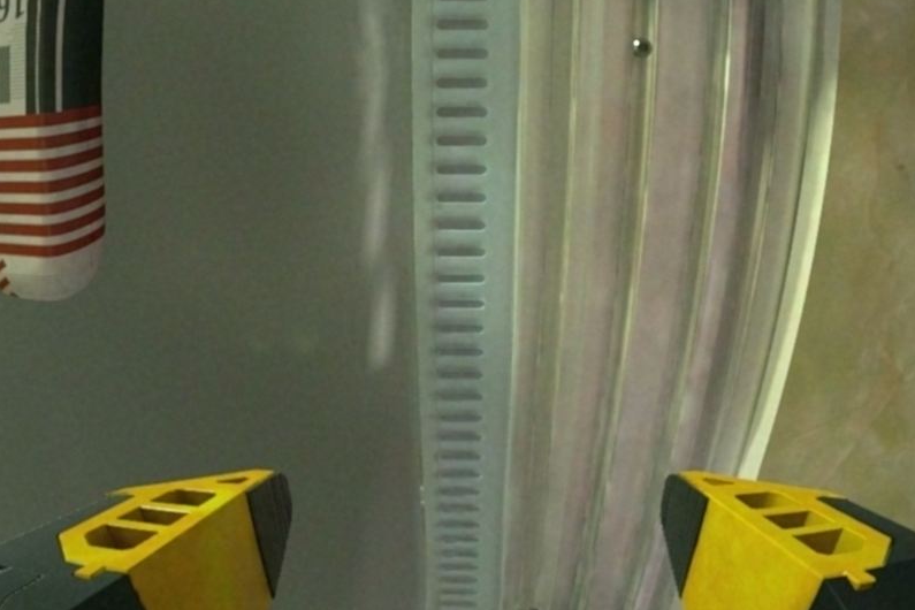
Q1. Robot, is the spot at (610,60) under 40 centimeters from your finger tips?
A1. Yes.

Q2. Which direction, left or right, aligns the end effector with the spot at (675,306)? Use a full sentence.
A2. The side of the gripper that the spot at (675,306) is on is the right.

Q3. In a straight line, how far is the spot at (836,306) from the fingertips? Round it. Use a full sentence.
A3. Measured from the fingertips, the spot at (836,306) is 20 centimeters away.

Q4. i need the depth for the spot at (675,306)
Round it. Use a full sentence.
A4. Measured from the camera, the spot at (675,306) is 24 centimeters away.

